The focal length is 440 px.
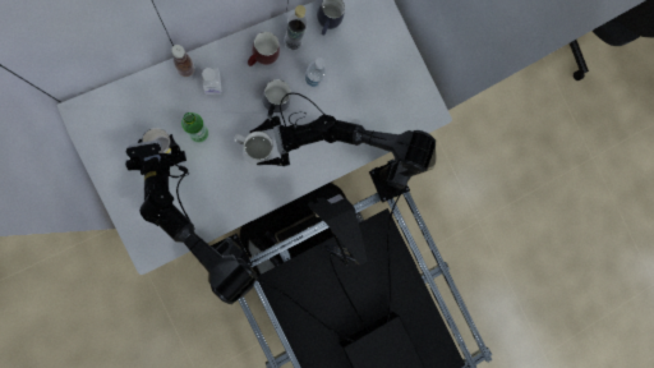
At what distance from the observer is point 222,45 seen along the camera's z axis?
1.45 metres

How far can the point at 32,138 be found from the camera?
107.3 cm

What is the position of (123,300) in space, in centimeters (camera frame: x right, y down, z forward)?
(-93.6, 53.7, 200.3)

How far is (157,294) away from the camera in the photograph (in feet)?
6.66

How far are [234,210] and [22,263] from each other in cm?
121.3

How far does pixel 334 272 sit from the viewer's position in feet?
4.96

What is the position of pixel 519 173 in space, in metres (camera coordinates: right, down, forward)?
(1.057, -0.060, 2.397)

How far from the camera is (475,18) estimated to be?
1.27 meters

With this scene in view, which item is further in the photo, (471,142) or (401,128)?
(471,142)

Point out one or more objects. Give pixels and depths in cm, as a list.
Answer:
- red cup [268, 44]: 147.5 cm
- white cup [256, 143]: 129.8 cm
- green drink bottle [197, 128]: 124.0 cm
- white yogurt bottle [208, 79]: 131.6 cm
- clear water bottle [311, 78]: 140.2 cm
- dark blue cup [332, 9]: 148.3 cm

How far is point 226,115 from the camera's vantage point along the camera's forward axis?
1437 mm

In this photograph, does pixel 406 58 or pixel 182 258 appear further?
pixel 182 258

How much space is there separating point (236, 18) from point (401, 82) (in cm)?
60.0

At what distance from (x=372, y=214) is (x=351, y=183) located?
0.19 m

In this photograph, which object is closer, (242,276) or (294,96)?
(242,276)

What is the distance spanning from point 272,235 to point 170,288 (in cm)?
57.1

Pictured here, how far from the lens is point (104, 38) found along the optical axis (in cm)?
114.7

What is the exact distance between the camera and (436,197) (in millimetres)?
2303
